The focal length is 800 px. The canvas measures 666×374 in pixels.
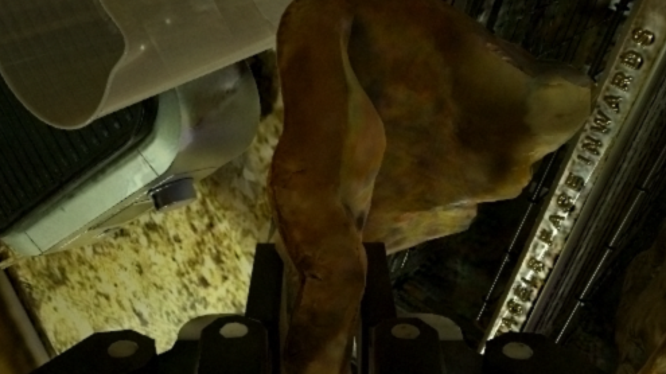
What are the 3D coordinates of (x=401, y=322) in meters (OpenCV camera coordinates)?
(0.012, 0.024, 0.143)

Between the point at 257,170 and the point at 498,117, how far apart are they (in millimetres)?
392

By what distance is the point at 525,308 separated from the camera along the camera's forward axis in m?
0.236

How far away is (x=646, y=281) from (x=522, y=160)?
0.133 meters

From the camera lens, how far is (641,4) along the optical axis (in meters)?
0.187

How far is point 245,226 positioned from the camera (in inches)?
23.05

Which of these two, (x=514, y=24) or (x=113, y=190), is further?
(x=113, y=190)

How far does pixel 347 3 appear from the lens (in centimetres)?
16.6

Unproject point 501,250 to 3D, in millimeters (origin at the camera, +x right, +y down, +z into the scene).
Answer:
(73, 28, 347)

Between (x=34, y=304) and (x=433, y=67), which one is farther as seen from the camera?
(x=34, y=304)

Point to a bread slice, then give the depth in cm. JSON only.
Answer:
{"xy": [401, 170], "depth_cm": 19.7}

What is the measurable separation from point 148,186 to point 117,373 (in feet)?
1.314

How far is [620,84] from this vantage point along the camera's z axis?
196 millimetres

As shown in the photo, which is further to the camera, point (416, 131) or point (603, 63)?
point (603, 63)

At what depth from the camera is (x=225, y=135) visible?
49.8 centimetres

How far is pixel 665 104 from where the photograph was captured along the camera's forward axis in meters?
0.242

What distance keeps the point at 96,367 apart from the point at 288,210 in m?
0.045

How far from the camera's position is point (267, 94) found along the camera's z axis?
20.76 inches
